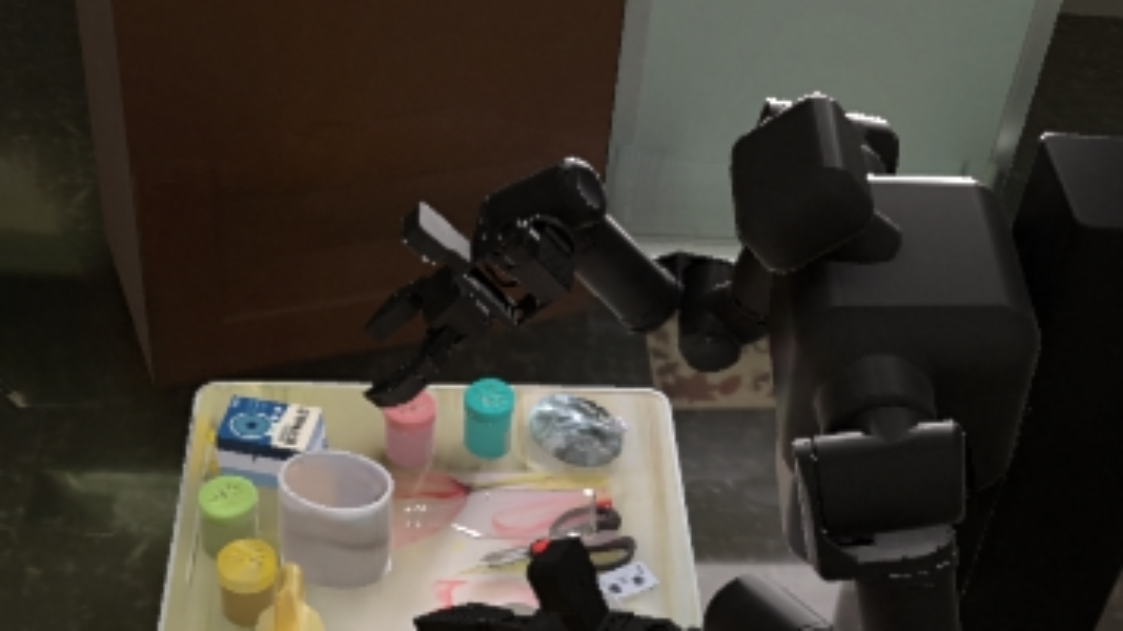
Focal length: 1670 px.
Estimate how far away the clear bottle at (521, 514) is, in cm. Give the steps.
Physical size ≈ 22.5 cm
Opposite edges: (403, 514), (596, 514)
Apparent size = 596 - 403 = 193 px
Distance = focal length · physical size / apparent size = 1670 · 22.5 / 193 = 194.7 cm
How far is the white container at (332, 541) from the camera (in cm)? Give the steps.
Physical size ≈ 15.0 cm
Opposite edges: (335, 451), (335, 586)
Apparent size = 586 - 451 = 135 px
Distance = focal length · physical size / apparent size = 1670 · 15.0 / 135 = 185.6 cm
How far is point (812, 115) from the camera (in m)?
1.471
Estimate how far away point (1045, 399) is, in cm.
156.3
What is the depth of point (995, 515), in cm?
166.6
